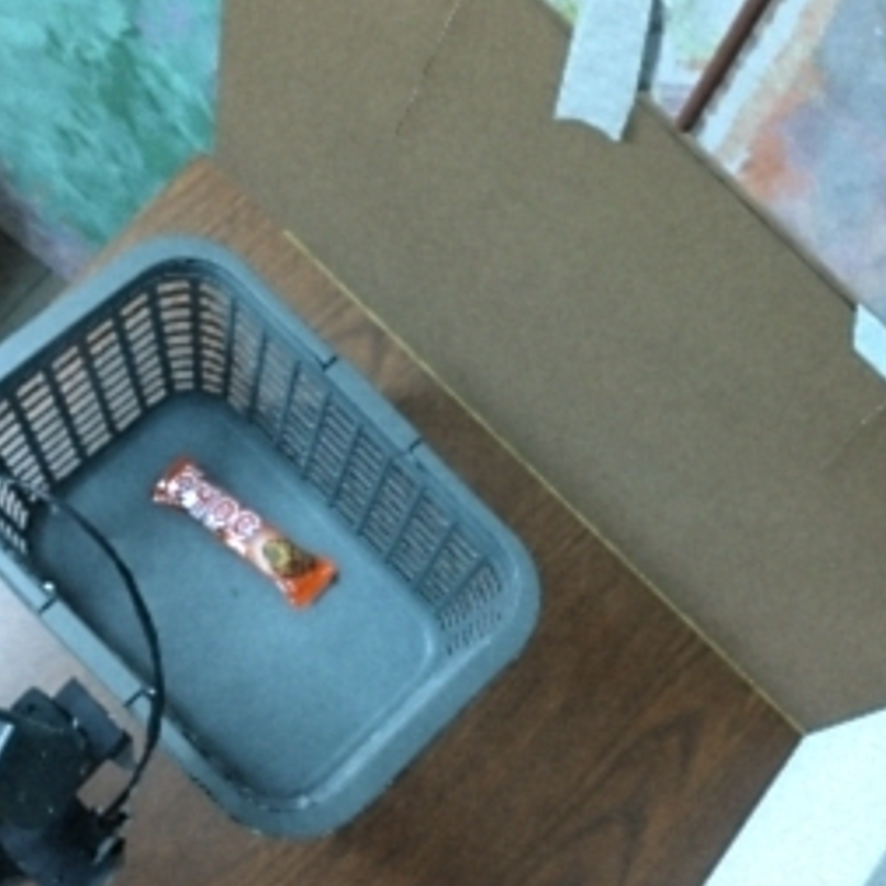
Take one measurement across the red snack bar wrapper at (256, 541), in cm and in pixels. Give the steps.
Real span ≈ 17.1 cm
Edge pixels: (168, 474), (318, 588)
Span in pixels = √((318 − 168)² + (588 − 474)²) = 188 px
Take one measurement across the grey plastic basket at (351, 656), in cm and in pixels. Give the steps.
Real span ≈ 44.1 cm
Edge pixels: (35, 317), (430, 740)
Span in pixels = √((430 − 35)² + (740 − 317)²) = 579 px
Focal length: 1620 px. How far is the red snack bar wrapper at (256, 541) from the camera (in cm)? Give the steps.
Distance = focal length × real span / span in pixels = 1620 × 17.1 / 188 = 147.4 cm
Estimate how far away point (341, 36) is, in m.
1.222
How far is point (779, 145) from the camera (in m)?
0.938
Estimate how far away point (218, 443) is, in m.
1.495
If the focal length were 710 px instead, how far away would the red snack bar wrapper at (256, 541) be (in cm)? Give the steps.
Distance = focal length × real span / span in pixels = 710 × 17.1 / 188 = 64.6 cm
